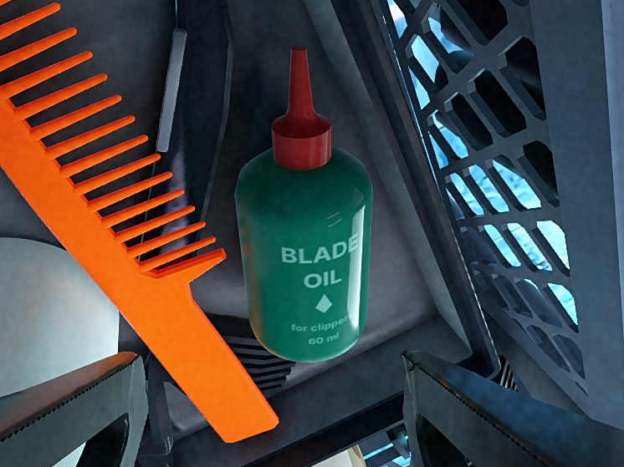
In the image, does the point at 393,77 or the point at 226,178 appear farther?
the point at 226,178

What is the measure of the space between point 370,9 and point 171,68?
0.056 meters

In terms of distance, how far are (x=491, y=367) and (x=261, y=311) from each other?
0.110 metres

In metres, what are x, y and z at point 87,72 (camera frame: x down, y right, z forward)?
(-0.046, -0.063, 0.155)

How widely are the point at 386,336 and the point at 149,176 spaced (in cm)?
13.3

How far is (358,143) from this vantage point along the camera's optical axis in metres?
0.193

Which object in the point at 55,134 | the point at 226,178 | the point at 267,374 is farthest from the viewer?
the point at 267,374

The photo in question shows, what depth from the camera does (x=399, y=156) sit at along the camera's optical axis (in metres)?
0.171

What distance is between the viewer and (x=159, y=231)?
0.593 ft

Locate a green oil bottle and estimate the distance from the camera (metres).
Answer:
(314, 288), 0.167 metres

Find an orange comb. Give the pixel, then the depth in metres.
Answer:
(195, 363), 0.209 metres

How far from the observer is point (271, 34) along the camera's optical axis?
6.39 inches

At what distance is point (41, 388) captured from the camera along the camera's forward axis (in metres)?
0.082

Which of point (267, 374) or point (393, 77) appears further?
point (267, 374)

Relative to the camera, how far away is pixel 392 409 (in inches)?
9.54

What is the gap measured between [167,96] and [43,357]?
76mm

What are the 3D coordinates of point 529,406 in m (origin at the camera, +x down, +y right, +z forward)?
(0.022, 0.028, 0.075)

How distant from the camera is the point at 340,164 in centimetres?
16.2

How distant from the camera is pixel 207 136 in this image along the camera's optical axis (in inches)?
6.51
